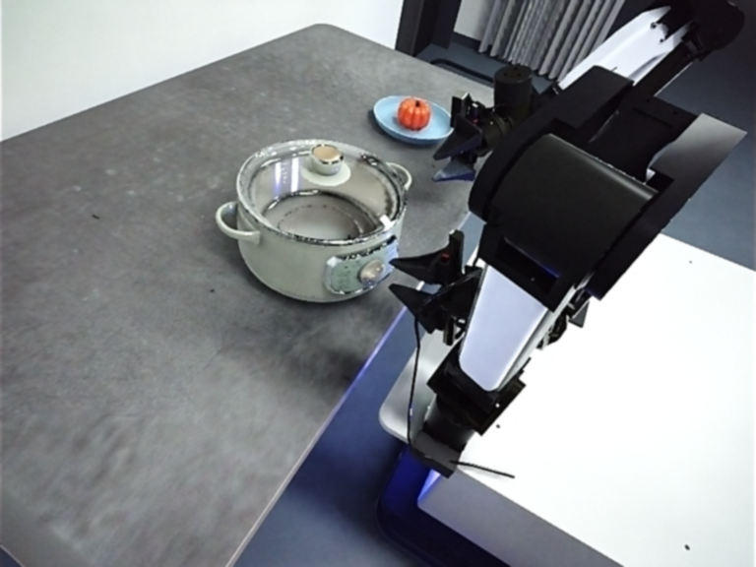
- In terms of depth, which comes first from the camera: the pumpkin or the clear glass lid?
1: the pumpkin 2: the clear glass lid
- 2
- Width of the pumpkin please.
1: 7.9 cm 2: 5.2 cm 3: 3.4 cm
- 1
- What depth would a depth sensor at the camera report for the green steamer?
1: 55.4 cm 2: 26.6 cm 3: 115.5 cm 4: 12.8 cm
- 1
- What's the as-the-crow-flies distance from the clear glass lid near (292, 181) to the pumpkin near (417, 119)?
1: 12.4 cm 2: 25.5 cm 3: 52.5 cm 4: 6.0 cm
- 3
